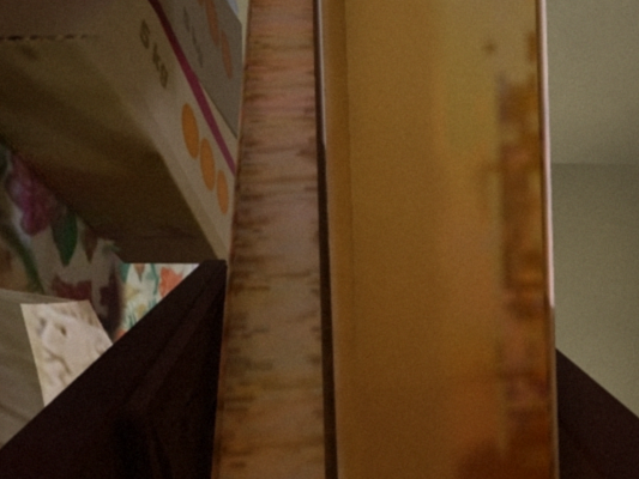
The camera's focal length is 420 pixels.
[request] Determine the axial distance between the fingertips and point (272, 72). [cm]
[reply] 1.5 centimeters more.
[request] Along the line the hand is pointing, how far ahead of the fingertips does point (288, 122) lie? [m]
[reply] 0.006 meters ahead.
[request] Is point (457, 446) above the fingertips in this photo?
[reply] Nope.
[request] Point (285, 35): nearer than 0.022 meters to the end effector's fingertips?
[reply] Nope.
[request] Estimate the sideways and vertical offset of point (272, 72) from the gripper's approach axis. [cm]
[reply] It's 0.9 centimeters to the left and 4.2 centimeters up in the gripper's frame.
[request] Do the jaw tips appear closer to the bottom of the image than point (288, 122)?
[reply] Yep.
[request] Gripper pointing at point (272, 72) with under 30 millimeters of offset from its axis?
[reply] Nope.
